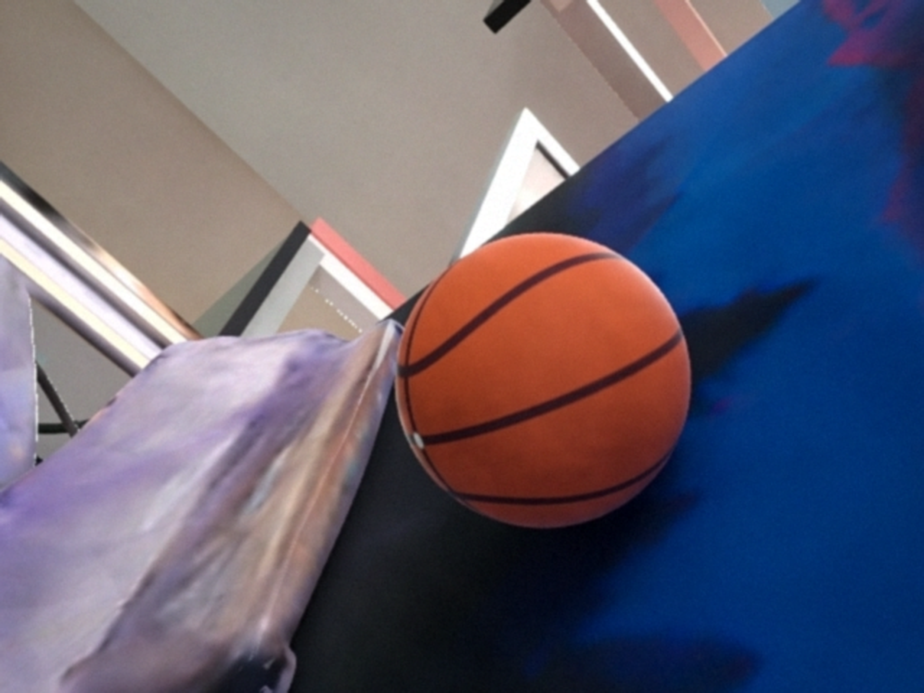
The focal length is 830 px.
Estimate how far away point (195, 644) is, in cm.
24.4
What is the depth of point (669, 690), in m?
0.14
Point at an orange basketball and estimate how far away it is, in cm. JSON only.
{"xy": [519, 410], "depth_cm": 14.6}
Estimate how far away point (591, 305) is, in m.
0.15
